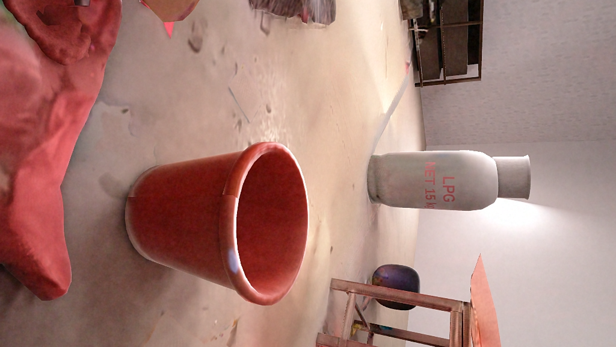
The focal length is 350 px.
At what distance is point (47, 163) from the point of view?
0.396 metres

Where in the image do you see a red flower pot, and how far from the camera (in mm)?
(169, 214), 464 mm

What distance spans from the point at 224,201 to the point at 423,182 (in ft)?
4.487

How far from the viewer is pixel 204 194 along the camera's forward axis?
44.0cm

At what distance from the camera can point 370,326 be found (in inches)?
59.89

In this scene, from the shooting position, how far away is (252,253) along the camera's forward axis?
593mm

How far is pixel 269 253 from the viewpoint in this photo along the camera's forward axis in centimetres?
58.8

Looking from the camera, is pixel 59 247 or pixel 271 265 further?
pixel 271 265

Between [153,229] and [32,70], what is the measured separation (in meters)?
0.233

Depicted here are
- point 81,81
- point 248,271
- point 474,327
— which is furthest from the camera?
point 474,327

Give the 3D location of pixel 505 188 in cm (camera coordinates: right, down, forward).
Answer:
(88.3, 6.9, 154.9)

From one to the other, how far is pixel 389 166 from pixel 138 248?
135.3 cm

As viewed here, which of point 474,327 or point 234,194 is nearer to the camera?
point 234,194

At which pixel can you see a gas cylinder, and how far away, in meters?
[444,186], 1.582 meters

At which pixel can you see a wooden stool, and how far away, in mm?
[455,340], 1042 mm

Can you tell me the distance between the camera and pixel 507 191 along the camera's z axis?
155.3 cm

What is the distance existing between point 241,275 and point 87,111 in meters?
0.286

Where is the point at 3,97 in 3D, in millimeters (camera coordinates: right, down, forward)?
(-295, -74, 335)

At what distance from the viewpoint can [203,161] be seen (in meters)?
0.497

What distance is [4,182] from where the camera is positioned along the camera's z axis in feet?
1.139
